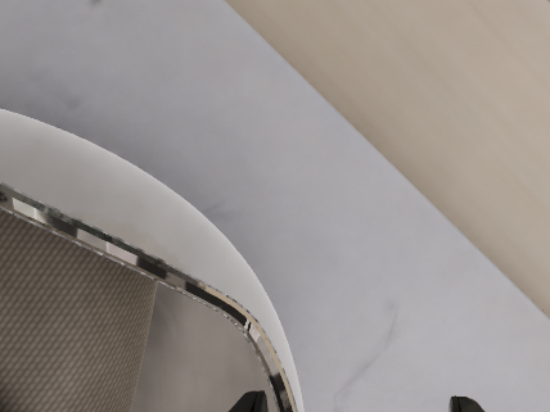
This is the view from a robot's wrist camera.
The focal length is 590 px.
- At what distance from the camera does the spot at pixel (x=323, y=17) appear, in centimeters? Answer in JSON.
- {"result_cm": 17.8}
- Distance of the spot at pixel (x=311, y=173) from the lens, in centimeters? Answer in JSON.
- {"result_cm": 16.5}
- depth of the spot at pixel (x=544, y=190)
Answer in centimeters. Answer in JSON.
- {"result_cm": 19.0}
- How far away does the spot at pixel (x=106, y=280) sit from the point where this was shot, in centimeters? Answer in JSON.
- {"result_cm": 12.2}
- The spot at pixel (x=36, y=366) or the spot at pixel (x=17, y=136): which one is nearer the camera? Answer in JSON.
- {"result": "spot at pixel (x=17, y=136)"}
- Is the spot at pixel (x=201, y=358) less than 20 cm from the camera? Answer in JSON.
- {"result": true}
